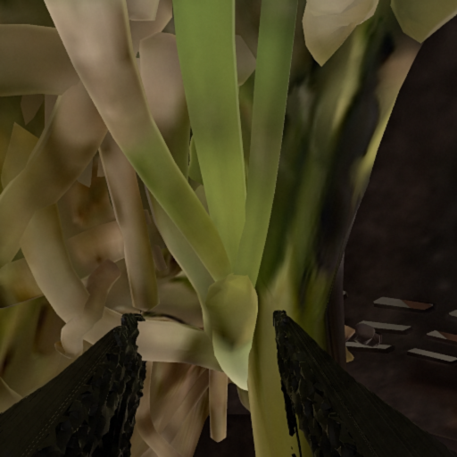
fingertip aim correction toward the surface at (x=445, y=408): 13.5 centimeters to the right / 11.3 centimeters down
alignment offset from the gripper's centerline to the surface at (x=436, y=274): 9.5 centimeters to the right / 1.0 centimeters down
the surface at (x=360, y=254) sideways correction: 6.0 centimeters to the right
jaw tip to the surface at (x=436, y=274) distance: 10.3 centimeters
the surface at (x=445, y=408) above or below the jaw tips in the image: below
